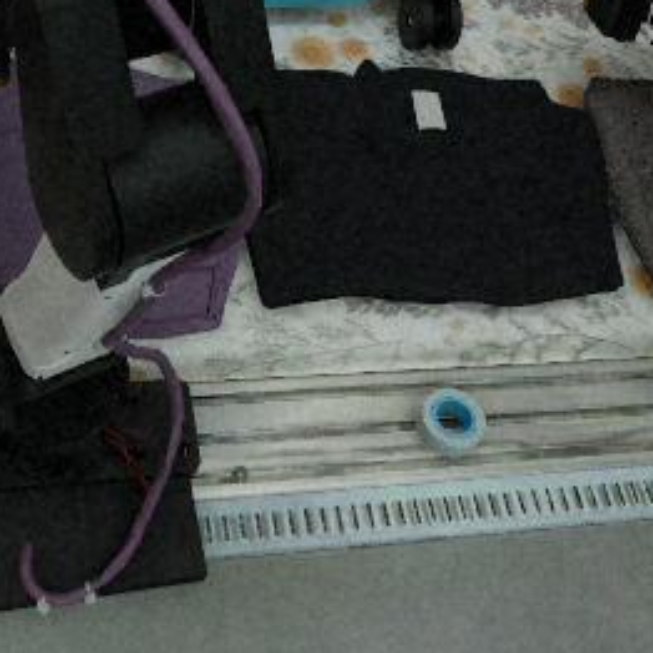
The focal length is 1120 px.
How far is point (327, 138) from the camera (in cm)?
96.7
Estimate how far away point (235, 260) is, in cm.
89.1
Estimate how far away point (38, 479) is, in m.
0.733
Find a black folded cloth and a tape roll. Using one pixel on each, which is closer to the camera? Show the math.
Black folded cloth: at (372, 200), depth: about 93.8 cm
Tape roll: at (474, 434), depth: about 82.6 cm
Compare the depths: 82.6 < 93.8
Closer: tape roll
